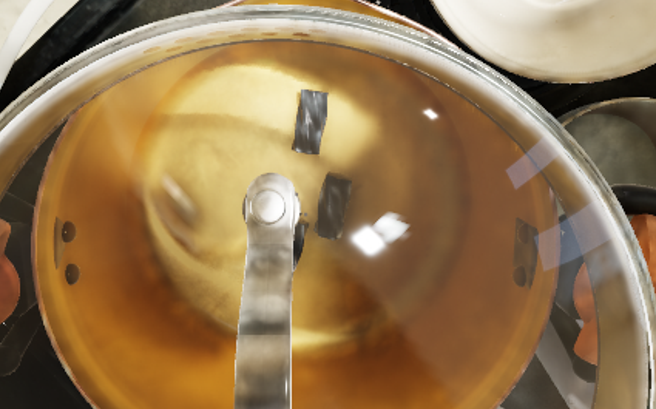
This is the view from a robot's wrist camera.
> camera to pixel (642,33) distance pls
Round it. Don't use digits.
Twenty-eight centimetres
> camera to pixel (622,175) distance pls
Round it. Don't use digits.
Thirty-seven centimetres
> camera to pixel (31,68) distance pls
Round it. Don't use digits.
Thirty-five centimetres
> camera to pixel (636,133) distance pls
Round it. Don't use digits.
Thirty-seven centimetres
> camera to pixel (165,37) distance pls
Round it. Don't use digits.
Fifteen centimetres
